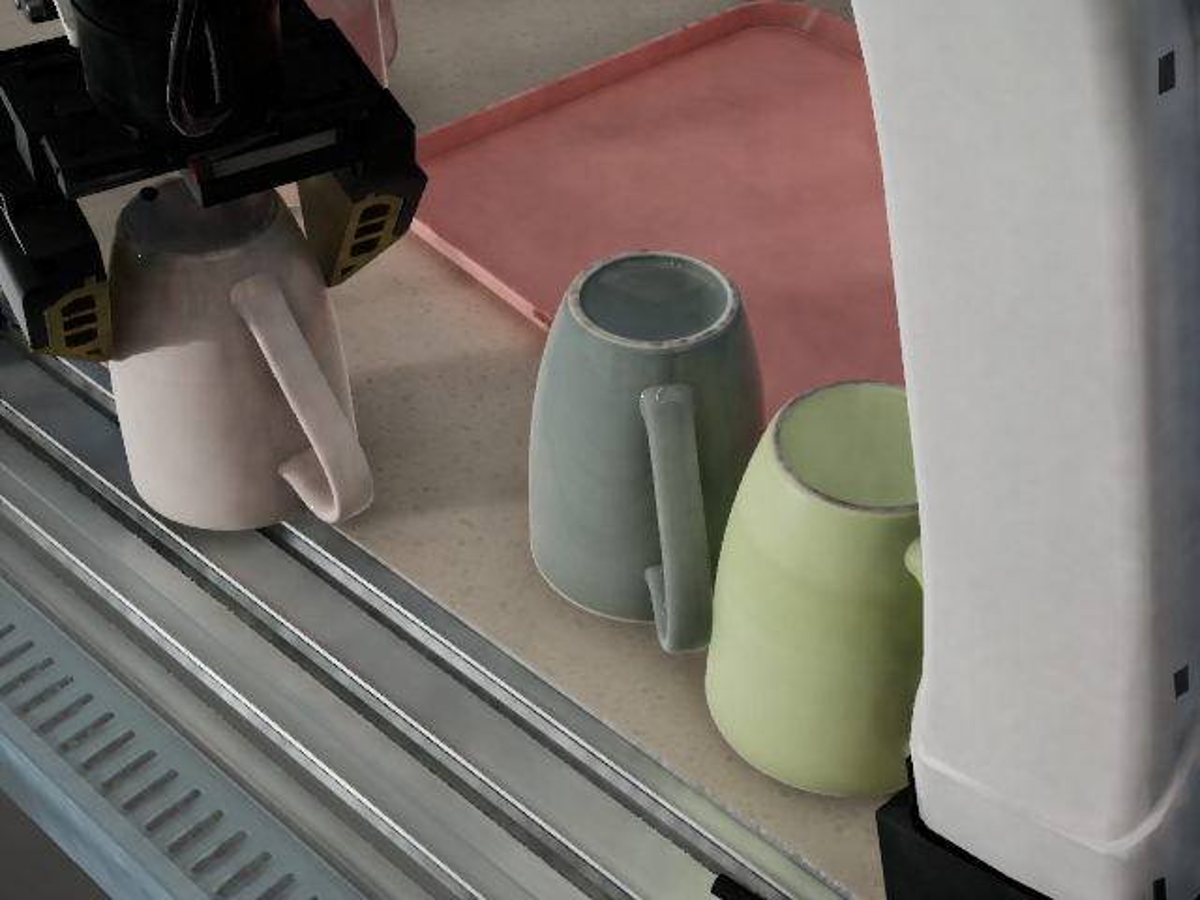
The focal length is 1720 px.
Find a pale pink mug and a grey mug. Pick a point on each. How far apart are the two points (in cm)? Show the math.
Pale pink mug: at (229, 443), depth: about 56.4 cm
Grey mug: at (625, 469), depth: about 52.3 cm
Offset across the image: about 12.9 cm
Depth offset = 56.4 - 52.3 = 4.1 cm
Distance = sqrt(offset across the image^2 + depth offset^2) = sqrt(12.9^2 + 4.1^2) = 13.5 cm
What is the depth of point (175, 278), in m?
0.534
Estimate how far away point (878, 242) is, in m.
0.724
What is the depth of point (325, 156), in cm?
51.2
